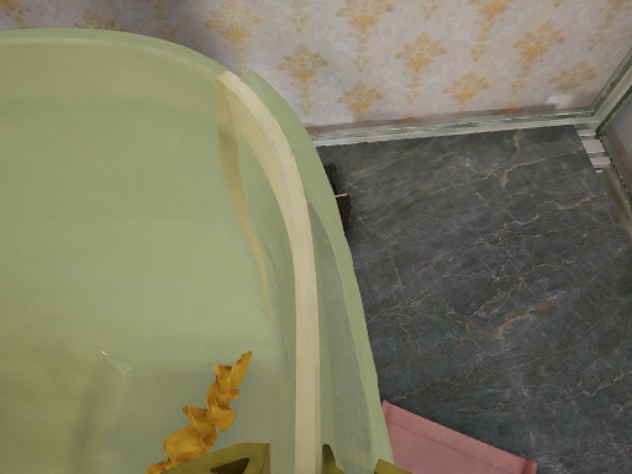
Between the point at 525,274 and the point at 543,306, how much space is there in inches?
1.53

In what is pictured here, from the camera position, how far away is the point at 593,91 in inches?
22.47

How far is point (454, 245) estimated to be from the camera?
482mm

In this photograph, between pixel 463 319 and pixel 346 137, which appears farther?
pixel 346 137

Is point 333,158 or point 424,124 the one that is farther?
point 424,124

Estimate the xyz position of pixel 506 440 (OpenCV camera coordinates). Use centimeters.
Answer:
(17.9, 19.1, 38.7)

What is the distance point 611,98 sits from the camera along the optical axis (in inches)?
21.68

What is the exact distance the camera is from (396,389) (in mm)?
412

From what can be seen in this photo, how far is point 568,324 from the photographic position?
43.3 cm

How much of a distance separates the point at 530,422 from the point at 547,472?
41 millimetres

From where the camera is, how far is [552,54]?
510 mm

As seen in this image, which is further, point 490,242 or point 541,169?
point 541,169

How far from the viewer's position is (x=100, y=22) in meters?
0.431

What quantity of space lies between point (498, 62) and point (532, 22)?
0.055m

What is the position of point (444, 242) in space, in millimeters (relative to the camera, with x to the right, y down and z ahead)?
(152, 7, 484)

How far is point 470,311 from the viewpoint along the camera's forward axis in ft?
1.458

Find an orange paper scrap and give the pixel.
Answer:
[225,419]

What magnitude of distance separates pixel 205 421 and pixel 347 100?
0.417 metres
